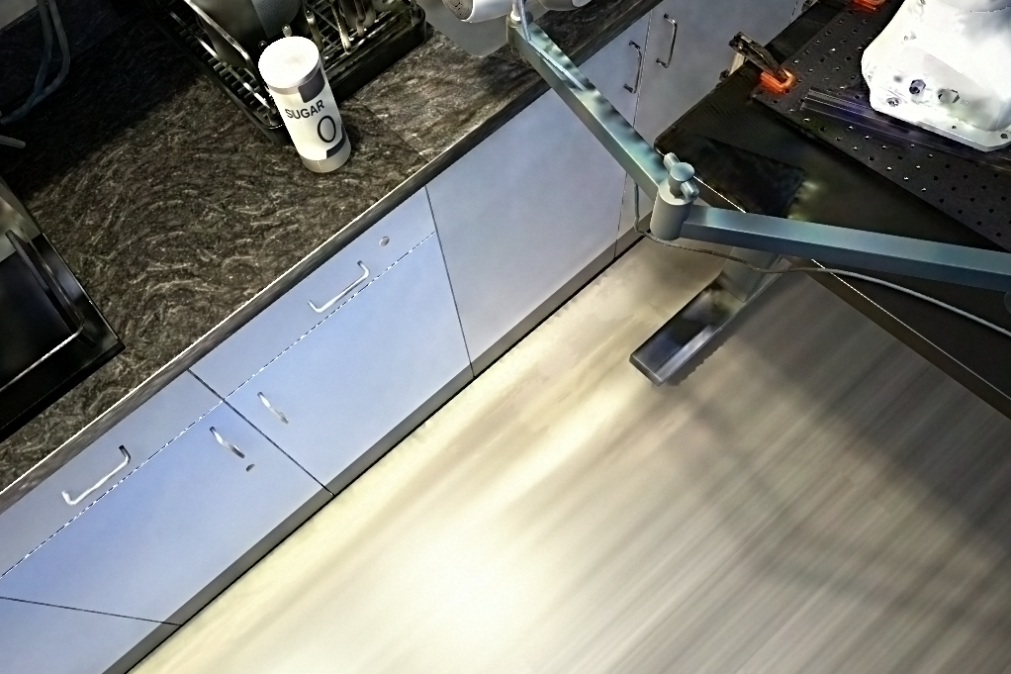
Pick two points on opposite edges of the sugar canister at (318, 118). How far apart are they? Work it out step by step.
Real size ≈ 7.3 cm
Opposite edges: (288, 131), (339, 111)
Size in the image = √((339 - 288)² + (131 - 111)²) = 55 px
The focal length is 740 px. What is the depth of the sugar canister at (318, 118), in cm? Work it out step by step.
Distance from the camera = focal length × real size / size in the image = 740 × 7.3 / 55 = 98.2 cm
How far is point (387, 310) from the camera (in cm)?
127.8
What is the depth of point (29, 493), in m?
0.984
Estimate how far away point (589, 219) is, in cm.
158.2
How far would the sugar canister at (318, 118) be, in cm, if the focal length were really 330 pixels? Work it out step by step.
Distance from the camera = focal length × real size / size in the image = 330 × 7.3 / 55 = 43.8 cm
